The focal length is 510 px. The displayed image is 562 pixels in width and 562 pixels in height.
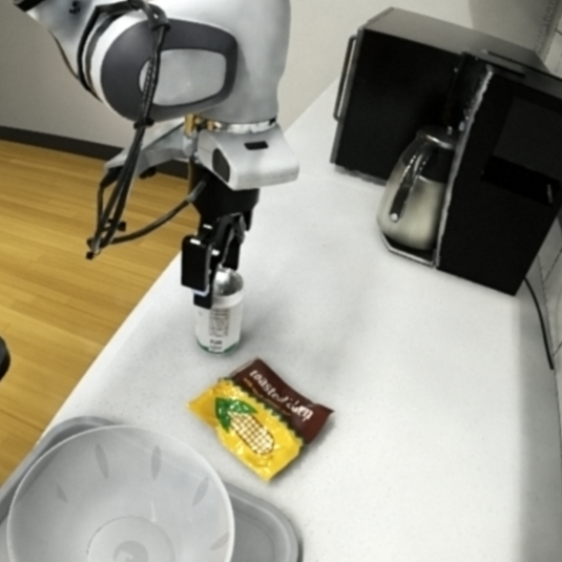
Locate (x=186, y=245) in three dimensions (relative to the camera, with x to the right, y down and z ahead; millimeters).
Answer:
(-91, -35, 484)

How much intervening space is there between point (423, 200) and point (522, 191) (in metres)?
0.169

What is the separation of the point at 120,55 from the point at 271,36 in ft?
0.417

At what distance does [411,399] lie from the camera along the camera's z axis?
0.632 m

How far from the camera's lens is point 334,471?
538mm

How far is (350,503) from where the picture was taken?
0.508 metres

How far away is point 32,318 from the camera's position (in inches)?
69.77

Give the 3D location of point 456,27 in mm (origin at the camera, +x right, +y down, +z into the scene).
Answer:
(443, -670, 1162)

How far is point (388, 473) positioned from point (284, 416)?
5.43 inches

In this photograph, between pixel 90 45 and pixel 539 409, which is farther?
pixel 539 409

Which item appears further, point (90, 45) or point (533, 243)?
point (533, 243)

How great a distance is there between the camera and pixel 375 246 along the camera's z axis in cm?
89.2

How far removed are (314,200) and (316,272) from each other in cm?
22.9

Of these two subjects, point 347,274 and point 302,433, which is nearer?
point 302,433

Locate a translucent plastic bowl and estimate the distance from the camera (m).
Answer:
[151,552], 0.432 m

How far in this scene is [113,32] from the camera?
33.8 cm

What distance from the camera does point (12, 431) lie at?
1398 millimetres

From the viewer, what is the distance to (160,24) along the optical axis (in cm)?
29.1

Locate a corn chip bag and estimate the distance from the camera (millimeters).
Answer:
(268, 434), 541 millimeters
